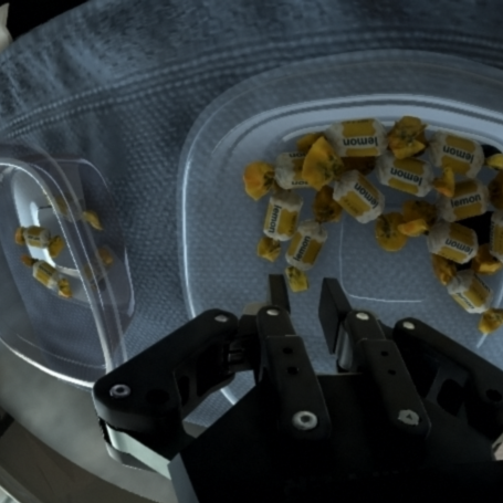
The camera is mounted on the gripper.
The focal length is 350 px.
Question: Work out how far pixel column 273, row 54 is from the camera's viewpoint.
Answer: Roughly 13.8 cm.

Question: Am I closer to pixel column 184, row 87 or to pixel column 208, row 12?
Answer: Pixel column 184, row 87.

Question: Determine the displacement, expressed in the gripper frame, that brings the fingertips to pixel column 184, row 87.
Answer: 6.0 cm to the left; 10.1 cm up; 2.6 cm forward.

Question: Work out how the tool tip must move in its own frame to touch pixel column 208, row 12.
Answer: 4.6 cm to the left; 13.8 cm up; 1.4 cm forward.

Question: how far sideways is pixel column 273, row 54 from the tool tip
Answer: 1.5 cm to the left.

